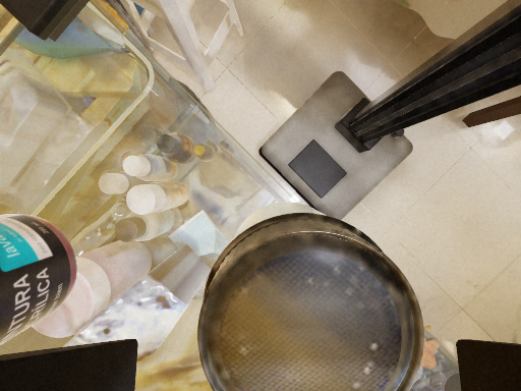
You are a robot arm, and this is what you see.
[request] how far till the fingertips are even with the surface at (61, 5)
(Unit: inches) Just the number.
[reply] 2.0
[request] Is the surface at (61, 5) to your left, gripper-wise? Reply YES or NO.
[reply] YES
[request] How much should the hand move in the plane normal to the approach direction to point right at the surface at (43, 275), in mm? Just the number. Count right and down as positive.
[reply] -126, -11
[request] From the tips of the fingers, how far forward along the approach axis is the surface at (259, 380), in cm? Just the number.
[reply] 0.7
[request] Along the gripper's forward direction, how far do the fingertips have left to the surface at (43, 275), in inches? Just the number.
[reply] 2.3
